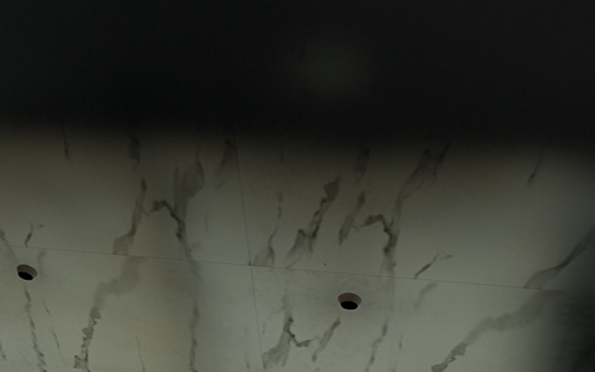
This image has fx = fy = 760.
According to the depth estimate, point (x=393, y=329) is forty-nine inches from the camera.
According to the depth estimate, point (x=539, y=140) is thirty-seven inches from the camera.
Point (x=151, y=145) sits forty inches from the camera.
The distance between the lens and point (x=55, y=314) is fifty-three inches.
